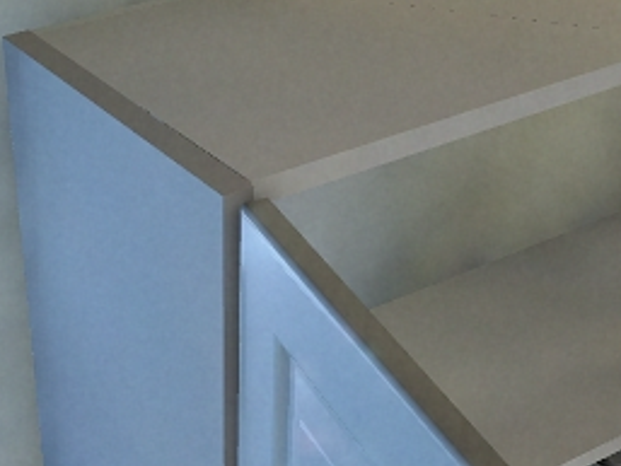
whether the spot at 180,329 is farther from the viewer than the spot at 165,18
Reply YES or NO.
NO
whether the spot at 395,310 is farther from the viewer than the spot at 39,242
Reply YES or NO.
YES
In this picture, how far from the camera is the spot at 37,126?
around 99.5 centimeters
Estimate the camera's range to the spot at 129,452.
around 103.0 centimeters
